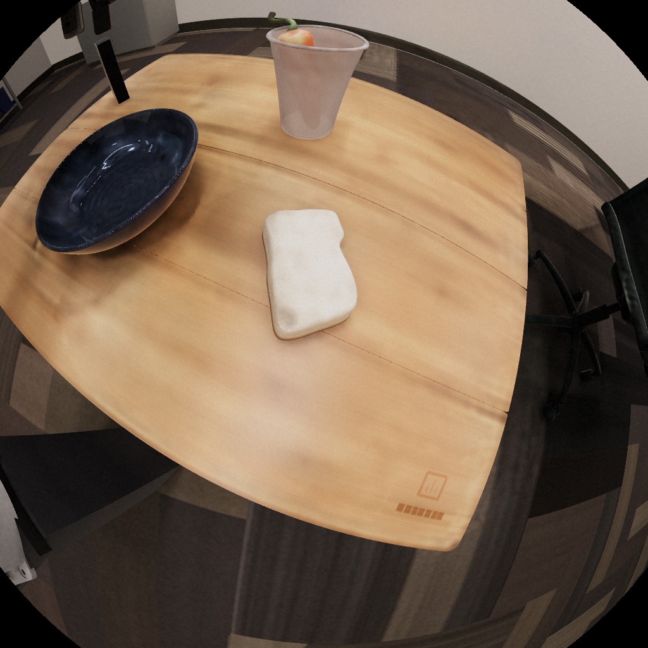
Depth of pixel column 64, row 381 from the viewer in mm? Roughly 605 millimeters.
how far is the translucent cup near column 305, row 107 from the white block near column 303, row 290 in real life
(in mm) Around 211 millimeters.
Which sits closer to the camera, pixel column 224, row 105 or the office chair near column 636, row 278, in this frame? The closer one is pixel column 224, row 105.
What depth would a depth sensor at the camera report for the translucent cup near column 305, row 107 in mm? Looks like 239 millimeters.
Distance between pixel column 35, row 441 and the dark blue dish near column 123, row 190 please
(in mm) Best guess: 366 millimeters.
Give the depth of the dark blue dish near column 123, row 190 relative to the camera. (in mm) Looks like 232 millimeters.
Can you tell how far pixel column 541, row 466 is from the camera in mm? The camera is 727 millimeters from pixel column 541, row 466.
So how far away from us is the white block near column 303, row 290 in this picture in mm? Approximately 209 millimeters.
